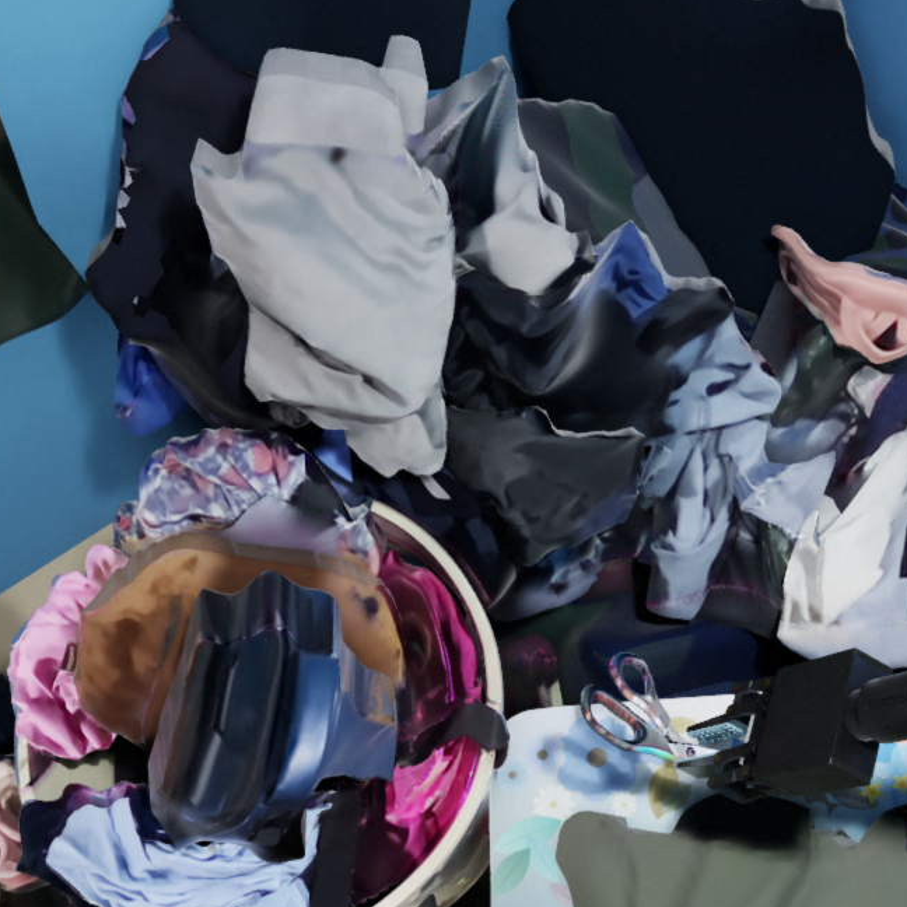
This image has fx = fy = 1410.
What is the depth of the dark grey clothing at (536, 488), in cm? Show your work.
True span ≈ 15.0 cm
Edge pixels: (526, 566), (547, 416)
Span in the image = sqrt((547 - 526)^2 + (566 - 416)^2) = 151 px
Distance = focal length * true span / span in the image = 1410 * 15.0 / 151 = 140.1 cm
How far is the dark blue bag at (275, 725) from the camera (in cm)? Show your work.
True span ≈ 23.0 cm
Edge pixels: (258, 858), (295, 583)
Span in the image = sqrt((295 - 258)^2 + (858 - 583)^2) = 277 px
Distance = focal length * true span / span in the image = 1410 * 23.0 / 277 = 117.1 cm
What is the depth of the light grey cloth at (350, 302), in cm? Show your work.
True span ≈ 38.4 cm
Edge pixels: (281, 47), (396, 471)
Span in the image = sqrt((396 - 281)^2 + (471 - 47)^2) = 439 px
Distance = focal length * true span / span in the image = 1410 * 38.4 / 439 = 123.3 cm
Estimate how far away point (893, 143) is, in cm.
201.0
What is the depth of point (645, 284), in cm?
148.8
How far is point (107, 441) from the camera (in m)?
1.87
